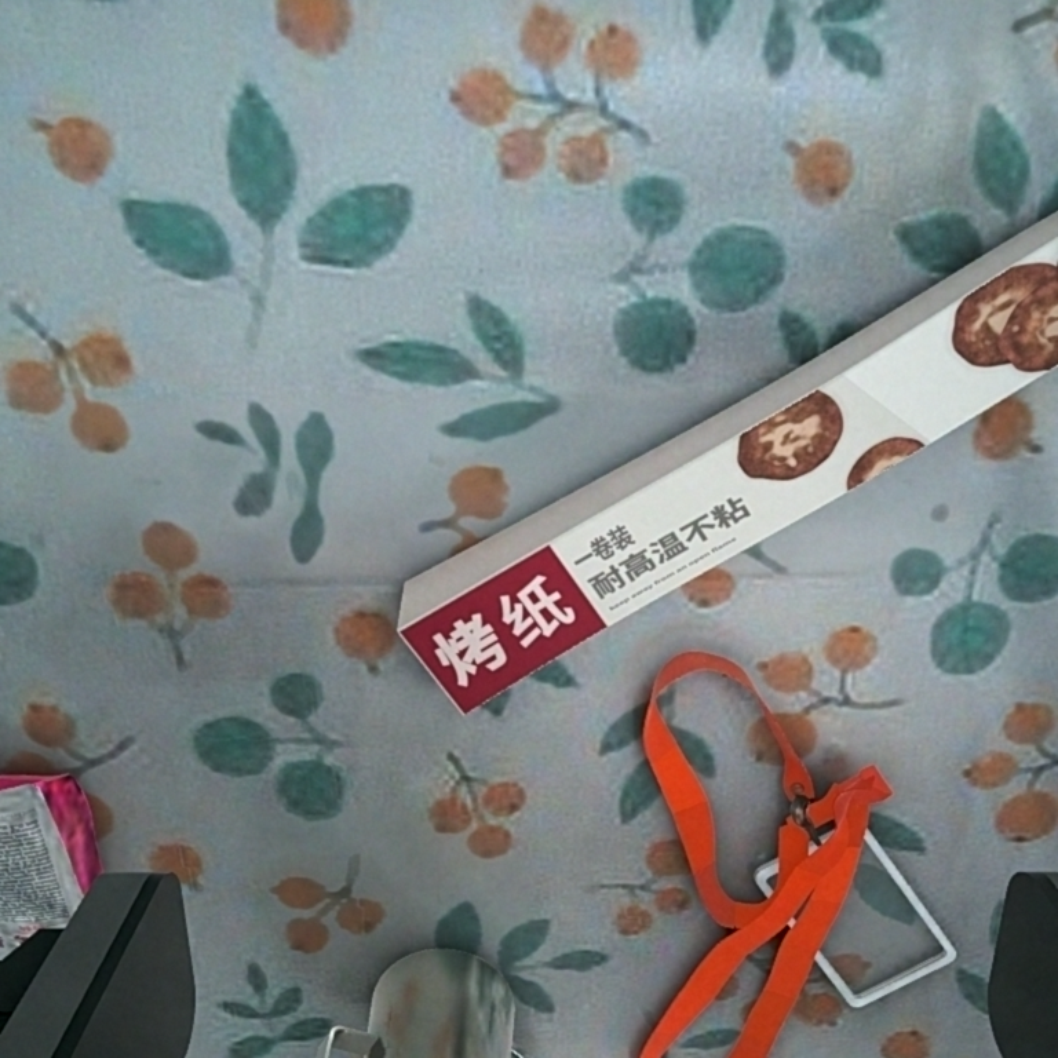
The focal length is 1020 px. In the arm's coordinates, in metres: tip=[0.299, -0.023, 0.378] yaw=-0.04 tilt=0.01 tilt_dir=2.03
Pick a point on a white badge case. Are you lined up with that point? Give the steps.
White badge case: pixel (863, 953)
Spot straight below the gripper: (551, 377)
Error right in the picture ~ 0.151 m
Error up in the picture ~ -0.277 m
Picture right, in the arm's axes = (cos(yaw), sin(yaw)) = (cos(-0.04), sin(-0.04)) = (0.999, -0.040)
Picture up, in the arm's axes = (-sin(yaw), cos(yaw)) = (0.040, 0.999)
Move = error right * picture right + error up * picture up = 0.151 * (0.999, -0.040) + (-0.277) * (0.040, 0.999) = (0.140, -0.283) m
Goal = tip + move = (0.299, -0.023) + (0.140, -0.283) = (0.439, -0.306) m
Length of the move = sqrt(0.140**2 + (-0.283)**2) = 0.316 m
Lined up (within 0.02 m)? 0.316 >= 0.02, so no
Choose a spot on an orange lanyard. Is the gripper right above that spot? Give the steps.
Orange lanyard: pixel (774, 916)
Spot straight below the gripper: (551, 377)
Error right in the picture ~ 0.104 m
Error up in the picture ~ -0.246 m
Picture right, in the arm's axes = (cos(yaw), sin(yaw)) = (cos(-0.04), sin(-0.04)) = (0.999, -0.040)
Picture up, in the arm's axes = (-sin(yaw), cos(yaw)) = (0.040, 0.999)
Move = error right * picture right + error up * picture up = 0.104 * (0.999, -0.040) + (-0.246) * (0.040, 0.999) = (0.094, -0.250) m
Goal = tip + move = (0.299, -0.023) + (0.094, -0.250) = (0.393, -0.273) m
Length of the move = sqrt(0.094**2 + (-0.250)**2) = 0.267 m
Lined up (within 0.02 m)? 0.267 >= 0.02, so no
